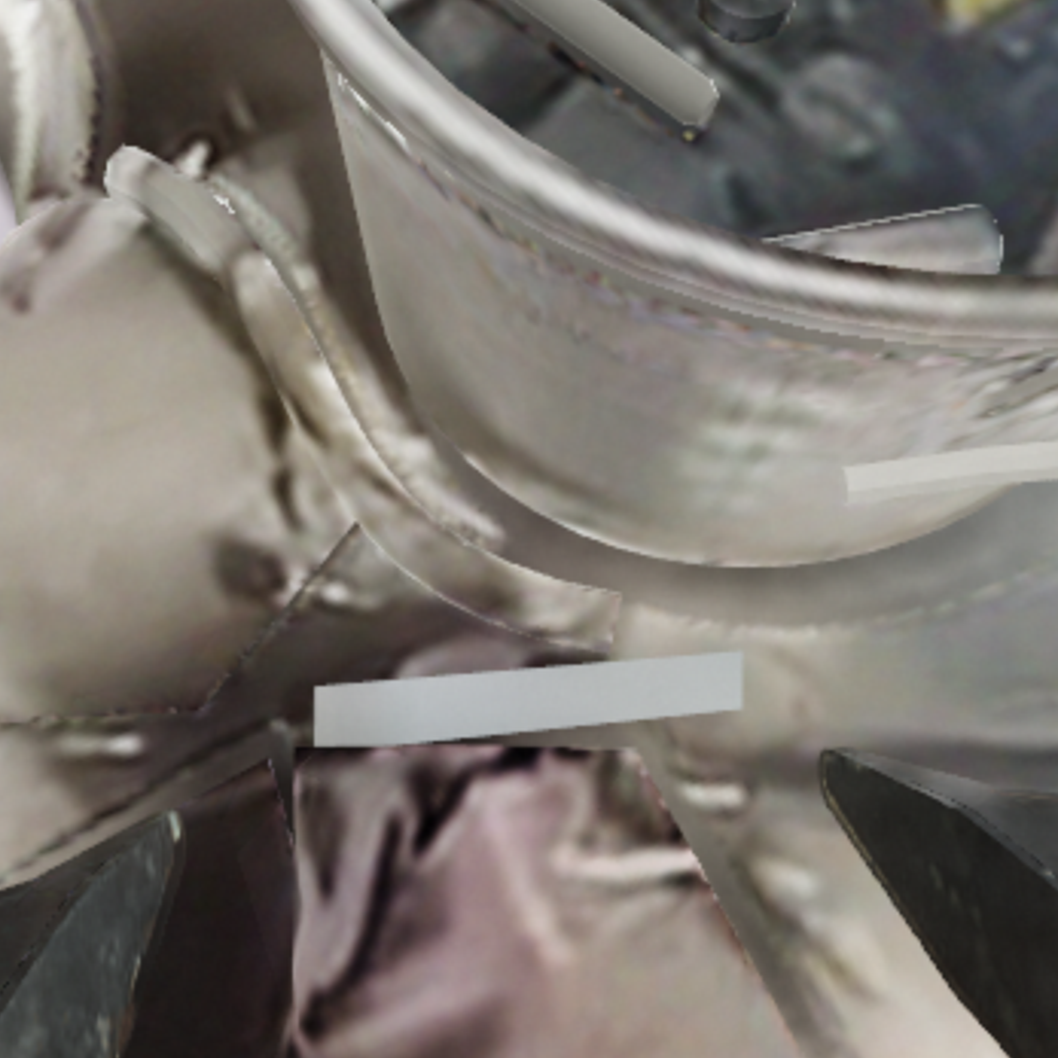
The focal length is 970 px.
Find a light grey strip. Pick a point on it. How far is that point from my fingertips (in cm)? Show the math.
Where the fingertips would meet: at (495, 779), depth ≈ 13.6 cm
Light grey strip: at (339, 708), depth ≈ 18.1 cm
Forward = object depth − fingertip depth = 18.1 − 13.6 = 4.5 cm
Right of the fingertips ≈ -2.6 cm
Down from the fingertips ≈ -0.6 cm
Straight-line distance = √(forward² + right² + down²) = √(4.5² + (-2.6)² + (-0.6)²) = 5.2 cm
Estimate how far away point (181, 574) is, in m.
0.180
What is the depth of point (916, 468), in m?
0.081
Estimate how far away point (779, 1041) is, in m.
0.156
